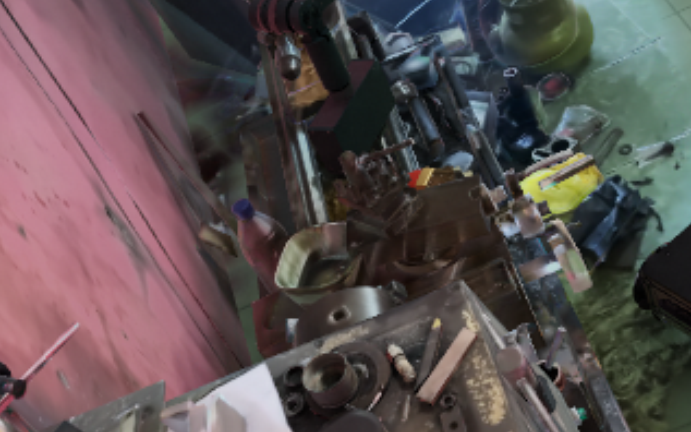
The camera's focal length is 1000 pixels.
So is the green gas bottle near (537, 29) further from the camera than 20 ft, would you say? No.
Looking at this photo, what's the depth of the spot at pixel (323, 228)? 4.5 ft.
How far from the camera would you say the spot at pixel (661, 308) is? 6.2 ft.
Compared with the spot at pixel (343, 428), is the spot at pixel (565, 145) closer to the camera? No.
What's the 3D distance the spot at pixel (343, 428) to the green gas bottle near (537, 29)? 6.8 ft.
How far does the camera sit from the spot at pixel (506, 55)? 9.3 ft.
